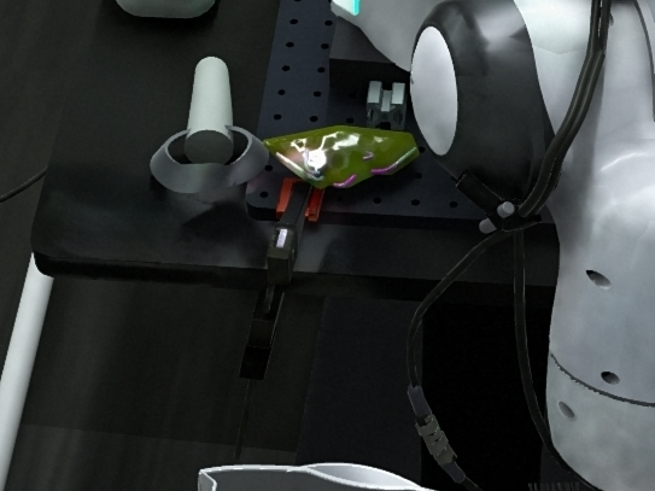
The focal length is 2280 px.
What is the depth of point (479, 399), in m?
1.66
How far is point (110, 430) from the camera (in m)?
2.51
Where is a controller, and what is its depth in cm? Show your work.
Pixel: (211, 122)
Opposite edges: (188, 121), (268, 160)
Span in pixels = √((268 - 188)² + (160 - 121)²) = 89 px
Real span ≈ 6.2 cm
Depth = focal length · real span / span in pixels = 2280 · 6.2 / 89 = 158.8 cm
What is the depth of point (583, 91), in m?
1.14
